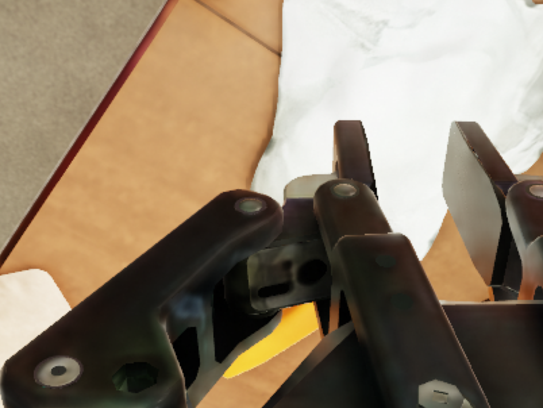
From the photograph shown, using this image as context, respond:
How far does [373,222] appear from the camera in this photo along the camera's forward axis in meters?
0.113

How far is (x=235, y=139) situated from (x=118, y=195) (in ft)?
0.194

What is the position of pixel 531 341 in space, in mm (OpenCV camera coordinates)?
(37, 19, 90)

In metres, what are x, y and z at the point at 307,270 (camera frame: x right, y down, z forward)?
(0.007, 0.013, 0.124)

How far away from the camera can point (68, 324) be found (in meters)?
0.091

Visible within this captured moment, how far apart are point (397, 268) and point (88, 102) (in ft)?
3.458

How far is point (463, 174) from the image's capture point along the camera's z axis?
0.151 m

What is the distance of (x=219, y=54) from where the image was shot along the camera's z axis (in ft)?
0.859

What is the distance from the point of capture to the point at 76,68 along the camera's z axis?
41.41 inches

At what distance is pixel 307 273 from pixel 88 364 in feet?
0.165

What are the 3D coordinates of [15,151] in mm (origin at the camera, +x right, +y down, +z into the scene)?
(-435, -89, 1121)

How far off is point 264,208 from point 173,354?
0.038m

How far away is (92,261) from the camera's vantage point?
31.0 cm

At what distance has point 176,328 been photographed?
9.9 cm

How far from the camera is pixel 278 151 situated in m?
0.279

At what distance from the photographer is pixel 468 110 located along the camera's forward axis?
0.893 feet
